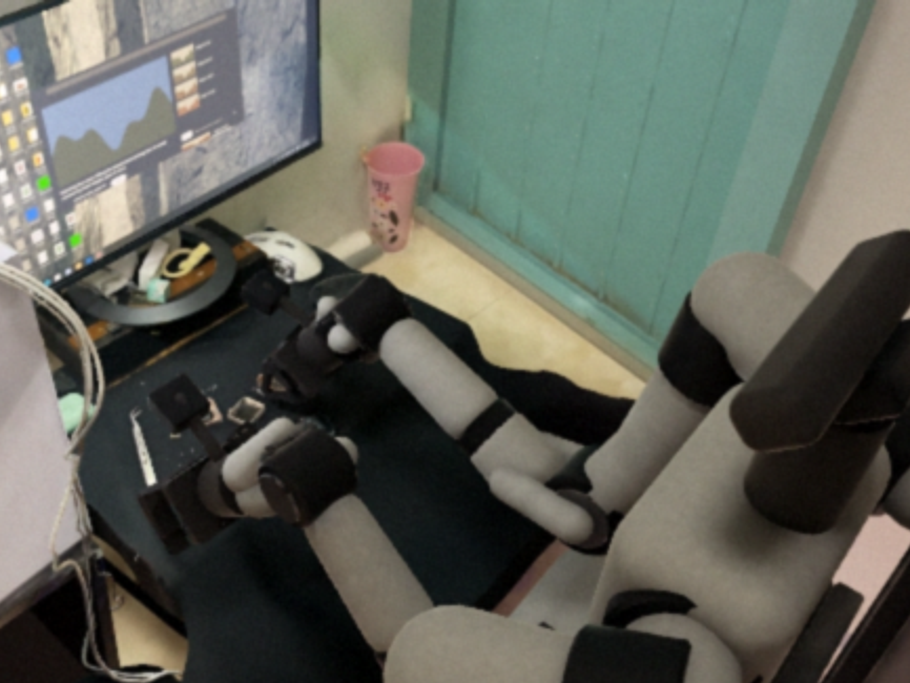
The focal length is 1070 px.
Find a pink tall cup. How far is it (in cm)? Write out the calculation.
Pixel: (402, 194)
Endpoints: (391, 142), (391, 251)
Size in the image = 251 - 142 = 109 px
Real size ≈ 18.7 cm
Distance from the camera = focal length * real size / size in the image = 1070 * 18.7 / 109 = 183.6 cm
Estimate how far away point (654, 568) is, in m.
0.611
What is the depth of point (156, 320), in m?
1.273
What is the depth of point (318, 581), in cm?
114.4
